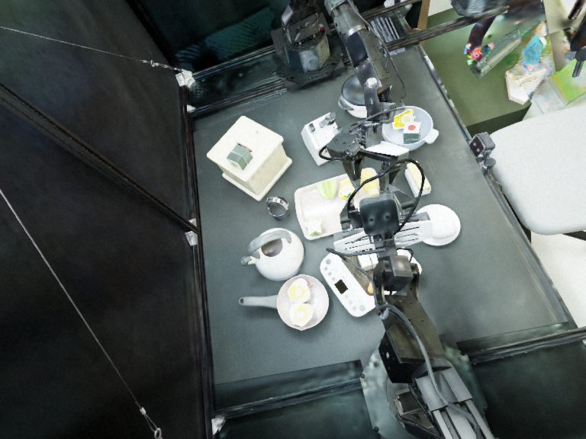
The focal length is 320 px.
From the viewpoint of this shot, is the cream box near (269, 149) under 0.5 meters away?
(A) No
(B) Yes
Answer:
A
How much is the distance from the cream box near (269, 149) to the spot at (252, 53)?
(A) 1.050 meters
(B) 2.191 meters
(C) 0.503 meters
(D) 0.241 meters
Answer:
C
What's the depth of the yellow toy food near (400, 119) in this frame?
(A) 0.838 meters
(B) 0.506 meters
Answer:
A
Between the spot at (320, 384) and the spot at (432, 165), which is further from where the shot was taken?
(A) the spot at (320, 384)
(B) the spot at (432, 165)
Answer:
B
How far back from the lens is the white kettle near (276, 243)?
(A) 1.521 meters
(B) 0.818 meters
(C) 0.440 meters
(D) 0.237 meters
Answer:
B
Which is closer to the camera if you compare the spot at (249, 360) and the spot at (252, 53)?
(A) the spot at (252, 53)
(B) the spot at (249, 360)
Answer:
B
